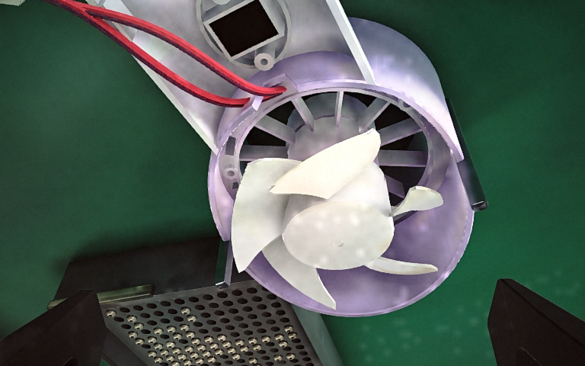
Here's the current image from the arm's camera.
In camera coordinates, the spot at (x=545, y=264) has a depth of eight inches.
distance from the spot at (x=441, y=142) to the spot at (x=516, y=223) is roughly three inches
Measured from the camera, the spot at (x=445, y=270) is five inches away.
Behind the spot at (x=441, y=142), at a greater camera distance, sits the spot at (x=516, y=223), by two inches.
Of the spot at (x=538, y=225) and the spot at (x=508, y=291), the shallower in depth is the spot at (x=508, y=291).
